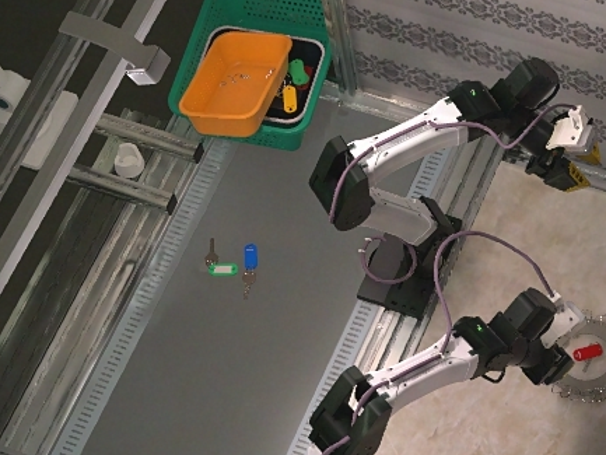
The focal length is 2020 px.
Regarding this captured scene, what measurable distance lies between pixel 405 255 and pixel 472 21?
0.403 m

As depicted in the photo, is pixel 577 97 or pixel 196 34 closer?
pixel 577 97

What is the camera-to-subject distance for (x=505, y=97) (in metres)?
3.114

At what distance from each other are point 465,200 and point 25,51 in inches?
63.76

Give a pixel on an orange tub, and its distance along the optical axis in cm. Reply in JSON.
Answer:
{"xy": [206, 105], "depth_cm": 352.4}

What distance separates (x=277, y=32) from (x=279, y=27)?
0.040ft

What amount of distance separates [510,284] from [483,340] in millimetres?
437

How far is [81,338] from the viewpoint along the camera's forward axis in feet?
11.367

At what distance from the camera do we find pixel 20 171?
4.591 meters

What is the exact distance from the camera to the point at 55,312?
11.466 feet

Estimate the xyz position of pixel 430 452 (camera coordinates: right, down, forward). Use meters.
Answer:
(0.207, 0.365, 3.263)

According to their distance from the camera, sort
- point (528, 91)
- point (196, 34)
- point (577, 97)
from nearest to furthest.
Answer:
point (528, 91) → point (577, 97) → point (196, 34)

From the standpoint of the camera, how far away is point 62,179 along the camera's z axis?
2.527m

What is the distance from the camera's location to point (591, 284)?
3.381m

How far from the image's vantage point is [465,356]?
2950 millimetres

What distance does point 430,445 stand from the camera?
327.0 cm

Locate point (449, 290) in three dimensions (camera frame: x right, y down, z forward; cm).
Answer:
(24.9, 10.7, 340.9)

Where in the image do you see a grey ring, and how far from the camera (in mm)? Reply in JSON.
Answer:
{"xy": [605, 378], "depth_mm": 3284}

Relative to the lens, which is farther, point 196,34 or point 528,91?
point 196,34
